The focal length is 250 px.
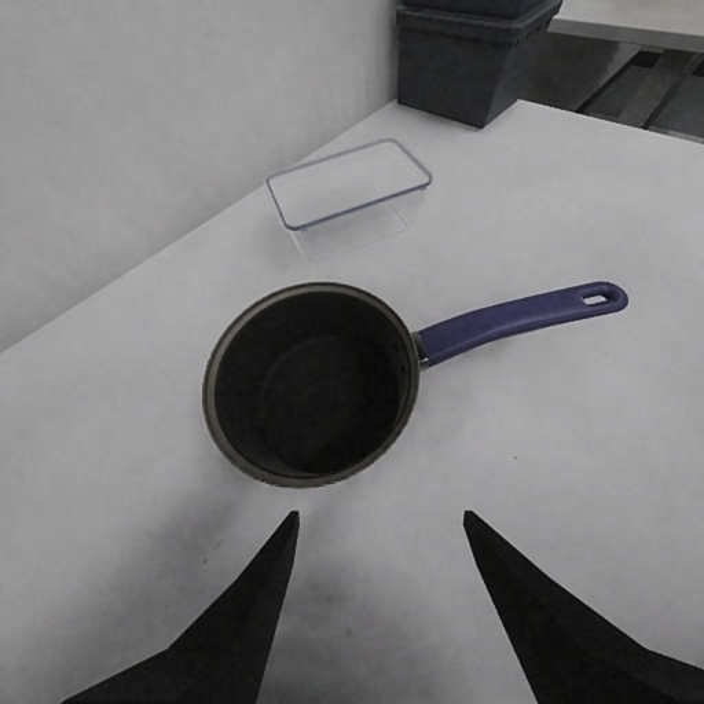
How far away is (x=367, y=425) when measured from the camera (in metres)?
0.261

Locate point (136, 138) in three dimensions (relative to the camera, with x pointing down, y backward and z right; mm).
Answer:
(-275, -323, -277)

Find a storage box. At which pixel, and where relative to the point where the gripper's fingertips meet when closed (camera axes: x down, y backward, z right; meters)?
(464, 87), offset (-0.572, -0.340, 0.192)

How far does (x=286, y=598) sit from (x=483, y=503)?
186 millimetres

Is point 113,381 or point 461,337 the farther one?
point 113,381

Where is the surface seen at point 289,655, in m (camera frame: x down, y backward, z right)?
(0.234, -0.194, -0.048)

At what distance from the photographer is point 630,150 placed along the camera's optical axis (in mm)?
431

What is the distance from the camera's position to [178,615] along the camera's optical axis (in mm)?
210

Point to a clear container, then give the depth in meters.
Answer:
[366,238], 0.359 meters

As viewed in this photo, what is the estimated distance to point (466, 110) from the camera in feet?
1.596

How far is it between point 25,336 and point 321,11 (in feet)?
2.140

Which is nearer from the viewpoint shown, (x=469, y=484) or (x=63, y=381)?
(x=469, y=484)

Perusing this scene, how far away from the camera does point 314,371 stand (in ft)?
0.961

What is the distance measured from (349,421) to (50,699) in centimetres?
31.0

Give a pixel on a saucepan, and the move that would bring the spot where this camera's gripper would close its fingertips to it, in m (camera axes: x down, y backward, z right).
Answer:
[356,388], offset (-0.043, -0.155, -0.009)

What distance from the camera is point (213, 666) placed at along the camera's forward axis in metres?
0.060

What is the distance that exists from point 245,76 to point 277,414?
484 mm

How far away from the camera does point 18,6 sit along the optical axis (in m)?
0.224

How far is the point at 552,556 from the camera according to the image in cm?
20.7
